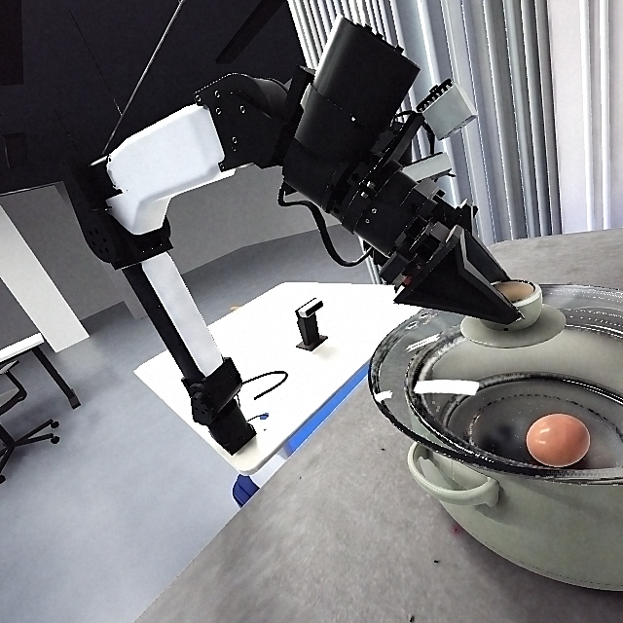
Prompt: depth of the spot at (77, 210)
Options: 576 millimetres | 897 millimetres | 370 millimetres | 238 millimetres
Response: 370 millimetres

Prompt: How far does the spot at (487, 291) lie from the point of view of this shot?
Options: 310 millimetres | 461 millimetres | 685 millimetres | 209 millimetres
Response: 209 millimetres

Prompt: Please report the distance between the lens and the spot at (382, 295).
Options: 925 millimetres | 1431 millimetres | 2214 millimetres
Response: 925 millimetres

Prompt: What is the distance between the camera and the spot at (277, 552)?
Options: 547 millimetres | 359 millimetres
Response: 359 millimetres

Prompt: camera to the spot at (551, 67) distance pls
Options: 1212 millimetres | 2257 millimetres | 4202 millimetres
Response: 1212 millimetres

